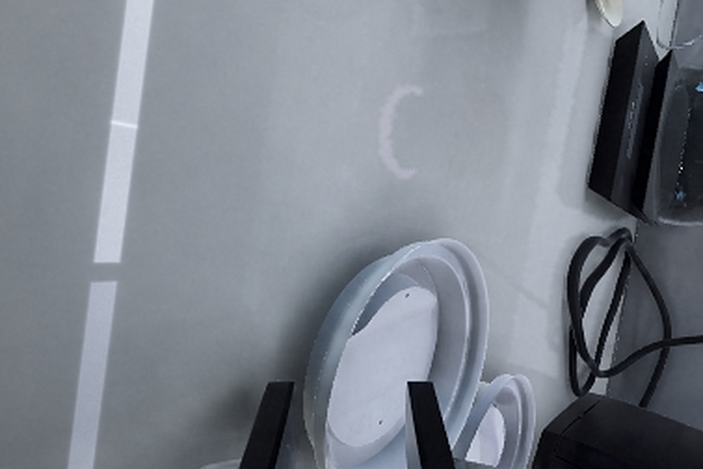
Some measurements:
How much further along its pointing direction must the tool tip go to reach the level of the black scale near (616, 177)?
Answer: 20.5 cm
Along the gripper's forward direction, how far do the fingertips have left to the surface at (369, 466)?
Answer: 3.3 cm
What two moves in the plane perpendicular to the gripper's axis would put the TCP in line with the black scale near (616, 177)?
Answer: right: 16.7 cm and up: 2.6 cm
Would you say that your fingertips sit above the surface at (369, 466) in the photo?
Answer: yes
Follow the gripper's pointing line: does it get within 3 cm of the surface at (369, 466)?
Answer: no
